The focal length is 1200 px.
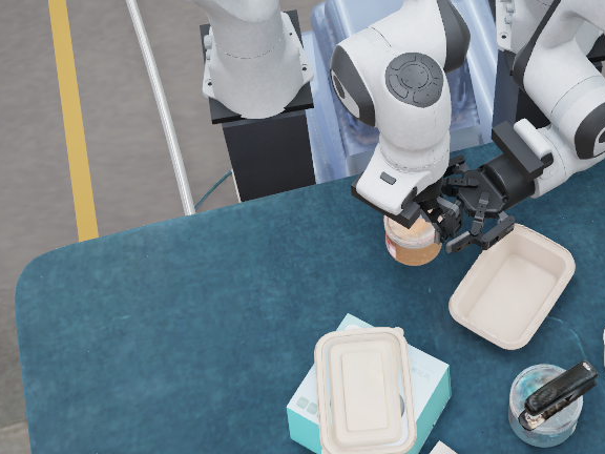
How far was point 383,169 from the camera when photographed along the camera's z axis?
58.77 inches

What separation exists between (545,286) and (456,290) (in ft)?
0.505

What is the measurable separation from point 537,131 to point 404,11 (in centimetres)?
30.5

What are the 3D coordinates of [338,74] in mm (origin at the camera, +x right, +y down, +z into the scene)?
(44, -186, 1457)

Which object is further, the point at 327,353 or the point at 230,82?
the point at 230,82

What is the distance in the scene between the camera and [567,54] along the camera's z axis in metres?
1.665

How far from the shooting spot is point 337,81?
4.834 ft

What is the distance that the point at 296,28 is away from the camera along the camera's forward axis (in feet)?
6.746

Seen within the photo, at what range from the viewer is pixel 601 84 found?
1.643 m

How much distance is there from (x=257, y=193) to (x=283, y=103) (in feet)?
0.823

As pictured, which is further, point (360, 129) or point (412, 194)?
point (360, 129)

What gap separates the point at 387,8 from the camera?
203.8 centimetres

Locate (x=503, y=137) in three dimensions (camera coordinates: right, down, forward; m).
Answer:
(0.282, -0.126, 1.676)

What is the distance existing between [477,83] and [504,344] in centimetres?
86.9

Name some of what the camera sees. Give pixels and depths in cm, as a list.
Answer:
- black stapler [583,378]: 158.6 cm
- beige food container [482,304]: 177.8 cm
- clear round tub [431,251]: 167.6 cm

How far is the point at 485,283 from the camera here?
5.837 ft

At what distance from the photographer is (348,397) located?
1611 mm

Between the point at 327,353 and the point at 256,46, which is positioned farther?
the point at 256,46
